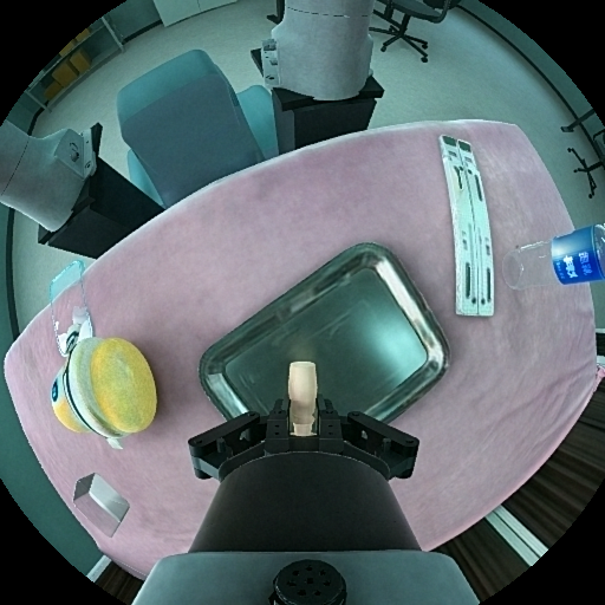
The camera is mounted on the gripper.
Estimate the true distance between the clear plastic bottle at column 563, row 265 and the yellow plush toy at column 84, row 390. (Unit: millimetres)
Answer: Approx. 527 millimetres.
What distance is the clear plastic bottle at column 563, row 265 from the camera at (millimetres)?
Answer: Approx. 152 millimetres.
closer one? the white folding stand at column 474, row 236 / the yellow plush toy at column 84, row 390
Answer: The yellow plush toy.
